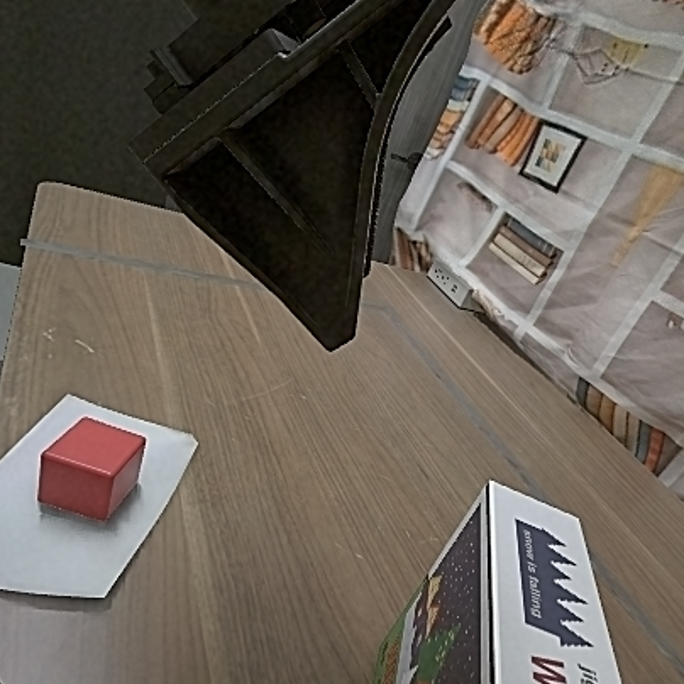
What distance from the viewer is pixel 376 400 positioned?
56.1 centimetres

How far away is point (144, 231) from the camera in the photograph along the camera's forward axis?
747 mm

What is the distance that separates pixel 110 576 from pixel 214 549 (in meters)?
0.062

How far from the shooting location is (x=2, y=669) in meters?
0.251

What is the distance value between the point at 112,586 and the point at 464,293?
0.777 meters

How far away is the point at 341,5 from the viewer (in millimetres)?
180

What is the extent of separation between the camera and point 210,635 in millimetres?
286

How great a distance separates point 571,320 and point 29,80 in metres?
1.699

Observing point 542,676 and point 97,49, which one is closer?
point 542,676

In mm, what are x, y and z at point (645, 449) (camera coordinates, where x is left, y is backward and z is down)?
(-461, -655, 165)

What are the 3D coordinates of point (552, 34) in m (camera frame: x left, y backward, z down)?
(-0.390, -0.870, -0.540)

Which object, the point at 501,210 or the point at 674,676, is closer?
the point at 674,676

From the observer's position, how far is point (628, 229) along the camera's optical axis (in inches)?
27.18

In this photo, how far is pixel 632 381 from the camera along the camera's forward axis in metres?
0.657

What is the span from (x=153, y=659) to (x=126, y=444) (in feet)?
0.417

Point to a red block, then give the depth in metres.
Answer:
(93, 488), 0.316 metres

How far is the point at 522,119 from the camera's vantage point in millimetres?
910

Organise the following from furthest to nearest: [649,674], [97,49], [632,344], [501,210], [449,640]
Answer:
[97,49], [501,210], [632,344], [649,674], [449,640]
